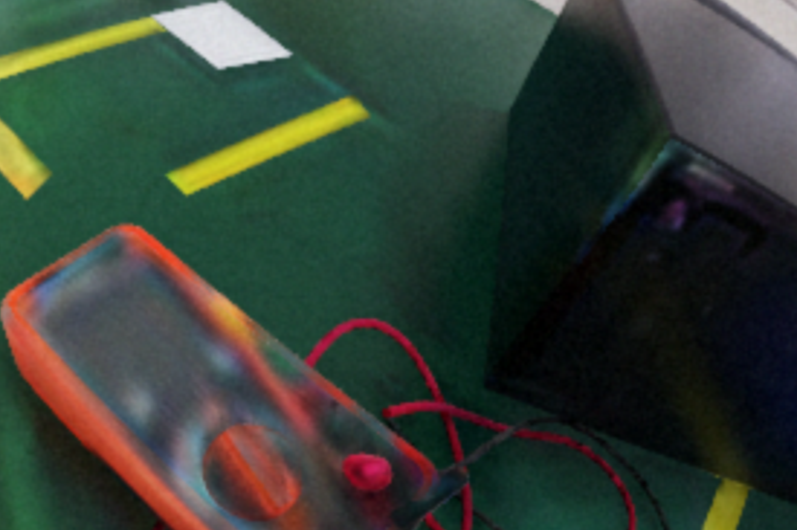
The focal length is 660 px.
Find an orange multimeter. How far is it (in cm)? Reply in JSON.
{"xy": [169, 360], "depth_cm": 25.7}
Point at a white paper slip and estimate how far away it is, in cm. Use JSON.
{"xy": [244, 39], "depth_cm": 53.6}
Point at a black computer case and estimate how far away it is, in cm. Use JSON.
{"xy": [697, 244], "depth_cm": 25.3}
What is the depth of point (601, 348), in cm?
30.9
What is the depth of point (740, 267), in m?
0.254
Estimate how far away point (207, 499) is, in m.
0.222
